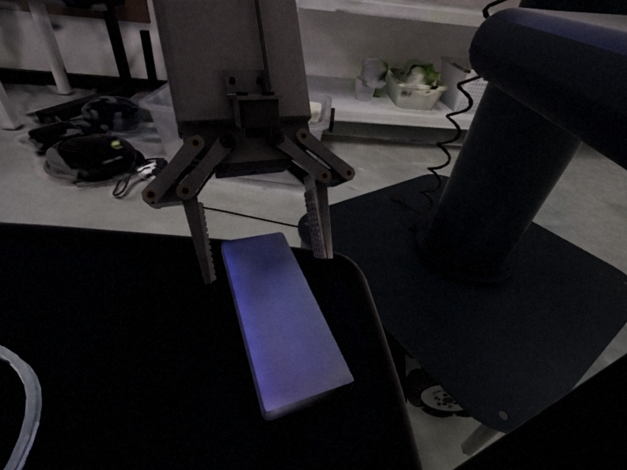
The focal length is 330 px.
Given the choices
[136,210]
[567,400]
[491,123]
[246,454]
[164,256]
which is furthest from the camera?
[136,210]

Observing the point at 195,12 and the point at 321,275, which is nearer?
the point at 195,12

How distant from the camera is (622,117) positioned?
75 mm

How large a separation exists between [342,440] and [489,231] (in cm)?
47.0

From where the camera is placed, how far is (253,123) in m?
0.194

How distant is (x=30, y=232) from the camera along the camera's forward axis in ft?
0.954

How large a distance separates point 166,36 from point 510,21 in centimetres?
19.0

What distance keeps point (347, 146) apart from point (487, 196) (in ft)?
3.928

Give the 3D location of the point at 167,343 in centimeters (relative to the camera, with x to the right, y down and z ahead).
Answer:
(-9.9, 7.4, 22.2)

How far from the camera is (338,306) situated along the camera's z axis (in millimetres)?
261

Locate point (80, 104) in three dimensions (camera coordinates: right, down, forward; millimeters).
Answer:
(-1148, -641, 1608)

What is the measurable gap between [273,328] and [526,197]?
1.526 ft

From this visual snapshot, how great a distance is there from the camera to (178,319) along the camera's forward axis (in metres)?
0.238

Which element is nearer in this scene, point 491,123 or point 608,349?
point 491,123

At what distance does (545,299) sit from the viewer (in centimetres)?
59.4

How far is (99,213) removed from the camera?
1055 mm

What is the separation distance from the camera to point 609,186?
62.05 inches

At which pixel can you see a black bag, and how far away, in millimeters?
(65,156), 1127 millimeters

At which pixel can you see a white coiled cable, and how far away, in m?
(12, 358), 0.192 m

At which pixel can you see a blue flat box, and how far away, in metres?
[301,348], 0.210 metres
